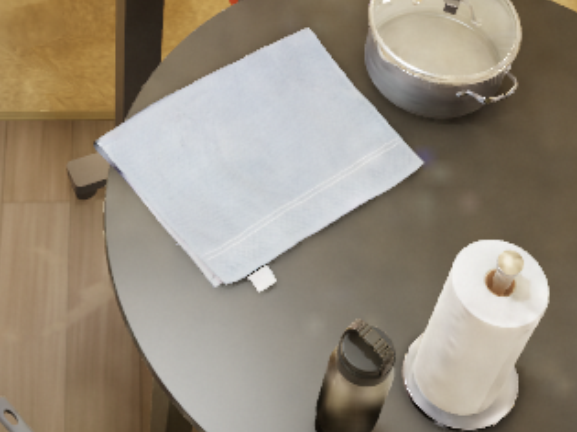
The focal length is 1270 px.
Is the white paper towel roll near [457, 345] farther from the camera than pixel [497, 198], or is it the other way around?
Pixel [497, 198].

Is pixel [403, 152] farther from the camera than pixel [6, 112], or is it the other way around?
Pixel [6, 112].

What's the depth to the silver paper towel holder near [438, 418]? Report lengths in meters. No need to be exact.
About 1.8 m.

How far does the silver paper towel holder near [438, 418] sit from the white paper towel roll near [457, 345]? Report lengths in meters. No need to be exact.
About 0.2 m.

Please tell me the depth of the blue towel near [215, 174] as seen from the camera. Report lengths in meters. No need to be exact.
About 2.0 m.

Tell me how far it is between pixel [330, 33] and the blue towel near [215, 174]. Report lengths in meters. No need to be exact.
About 0.4 m.

